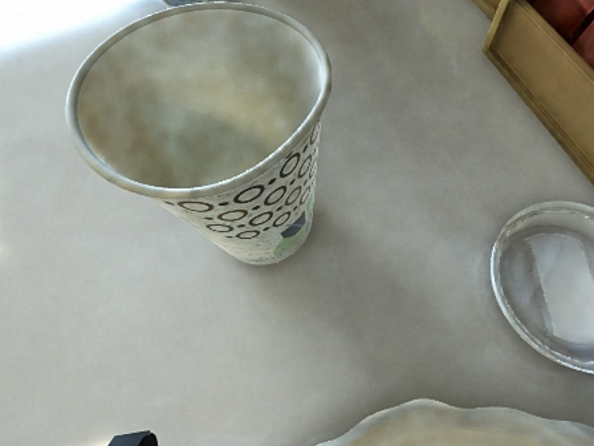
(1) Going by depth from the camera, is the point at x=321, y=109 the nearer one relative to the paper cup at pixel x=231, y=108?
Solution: Yes.
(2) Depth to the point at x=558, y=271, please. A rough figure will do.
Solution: ~19cm.
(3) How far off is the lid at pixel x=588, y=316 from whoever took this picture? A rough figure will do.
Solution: ~18cm.
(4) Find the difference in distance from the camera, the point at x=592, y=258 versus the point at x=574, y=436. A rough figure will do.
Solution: ~5cm.
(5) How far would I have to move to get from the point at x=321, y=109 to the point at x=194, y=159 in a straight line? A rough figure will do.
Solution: ~10cm.
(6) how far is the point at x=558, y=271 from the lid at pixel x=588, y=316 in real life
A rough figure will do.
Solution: ~3cm.
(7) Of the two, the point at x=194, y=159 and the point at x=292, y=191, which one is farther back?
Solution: The point at x=194, y=159.
